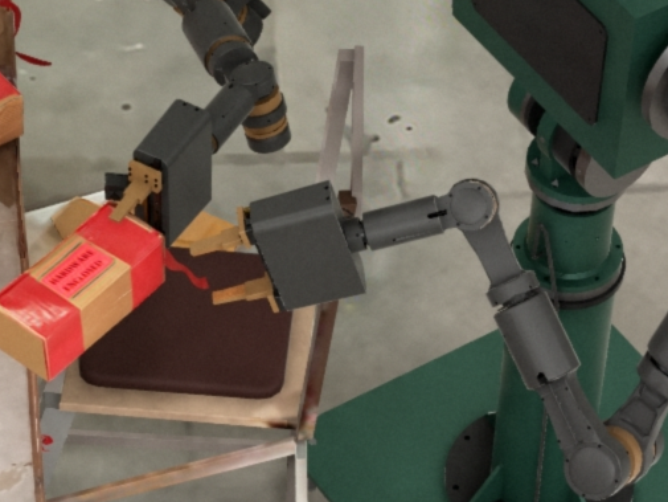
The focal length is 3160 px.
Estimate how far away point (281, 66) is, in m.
5.050
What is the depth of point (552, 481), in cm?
407.4
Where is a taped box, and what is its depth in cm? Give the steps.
Location: (77, 286)
Edge pixels: (17, 360), (165, 238)
Apparent size = √((165 − 17)² + (360 − 238)²) = 192 px
Physical size ≈ 20.2 cm
Depth = focal length × physical size ÷ apparent size = 3160 × 20.2 ÷ 192 = 332.5 cm
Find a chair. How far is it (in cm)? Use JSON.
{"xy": [303, 390], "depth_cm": 391.2}
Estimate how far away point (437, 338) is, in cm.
467.6
